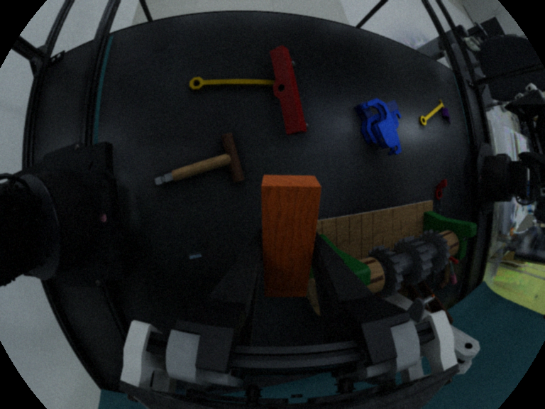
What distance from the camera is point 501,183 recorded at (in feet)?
0.973

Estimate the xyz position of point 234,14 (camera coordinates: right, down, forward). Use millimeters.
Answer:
(-64, -320, 247)

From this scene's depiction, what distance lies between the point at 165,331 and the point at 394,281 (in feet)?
1.132

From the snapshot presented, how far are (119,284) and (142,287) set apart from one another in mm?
43

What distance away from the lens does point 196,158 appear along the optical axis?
0.263 metres

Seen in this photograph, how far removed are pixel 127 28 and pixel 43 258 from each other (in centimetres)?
37.5

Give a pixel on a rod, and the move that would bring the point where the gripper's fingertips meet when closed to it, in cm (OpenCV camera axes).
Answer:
(248, 83), offset (-4.4, -19.3, 11.8)

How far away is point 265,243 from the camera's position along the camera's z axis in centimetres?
11.9

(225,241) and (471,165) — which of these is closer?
(225,241)

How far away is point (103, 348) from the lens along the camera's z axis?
0.807ft

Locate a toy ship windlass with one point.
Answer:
(387, 273)

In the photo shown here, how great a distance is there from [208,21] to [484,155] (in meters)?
0.716

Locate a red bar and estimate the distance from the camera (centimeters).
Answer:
(290, 93), 24.4 centimeters

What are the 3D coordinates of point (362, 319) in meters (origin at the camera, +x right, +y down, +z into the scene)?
(0.036, 0.045, 0.069)

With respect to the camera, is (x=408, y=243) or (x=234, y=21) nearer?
(x=408, y=243)

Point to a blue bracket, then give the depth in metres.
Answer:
(372, 118), 0.290 metres

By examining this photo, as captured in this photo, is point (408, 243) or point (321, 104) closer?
point (408, 243)

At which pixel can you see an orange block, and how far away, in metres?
(298,194), 0.104 metres

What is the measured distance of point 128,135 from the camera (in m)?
0.238

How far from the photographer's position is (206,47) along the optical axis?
0.247 m

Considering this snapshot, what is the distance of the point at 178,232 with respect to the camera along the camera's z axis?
0.266 metres

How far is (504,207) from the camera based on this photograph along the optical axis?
1.594 feet
